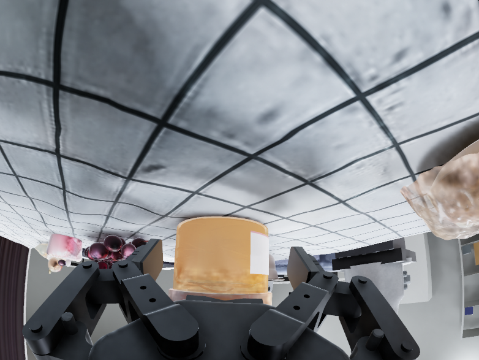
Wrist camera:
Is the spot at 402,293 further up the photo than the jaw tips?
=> No
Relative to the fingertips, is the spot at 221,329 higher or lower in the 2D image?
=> Lower
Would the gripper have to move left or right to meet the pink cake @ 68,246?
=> Left
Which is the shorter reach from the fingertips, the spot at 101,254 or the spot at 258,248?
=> The spot at 258,248
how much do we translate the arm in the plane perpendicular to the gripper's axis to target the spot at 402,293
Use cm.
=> 36.9cm right, 18.9cm down
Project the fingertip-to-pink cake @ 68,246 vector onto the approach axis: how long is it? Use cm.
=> 12.7cm
